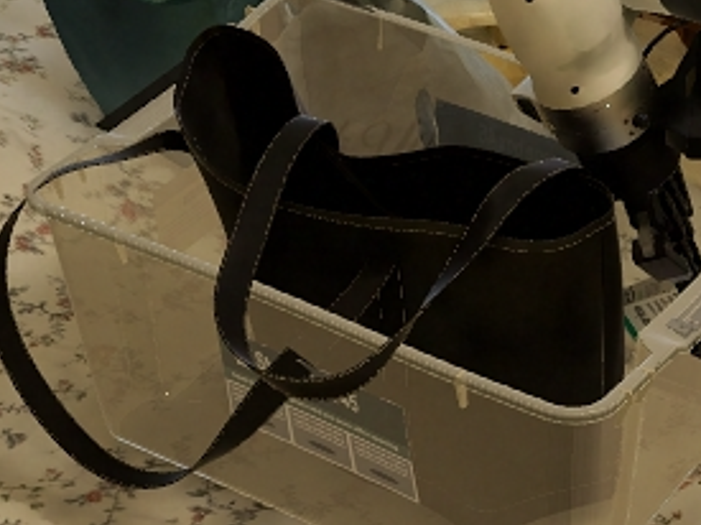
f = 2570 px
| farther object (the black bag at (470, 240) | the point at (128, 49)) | the point at (128, 49) |
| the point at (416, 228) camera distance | 1.9m |
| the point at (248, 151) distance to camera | 2.2m |
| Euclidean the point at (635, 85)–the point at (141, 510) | 0.5m |
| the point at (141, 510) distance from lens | 2.1m |
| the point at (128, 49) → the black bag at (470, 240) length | 0.7m |
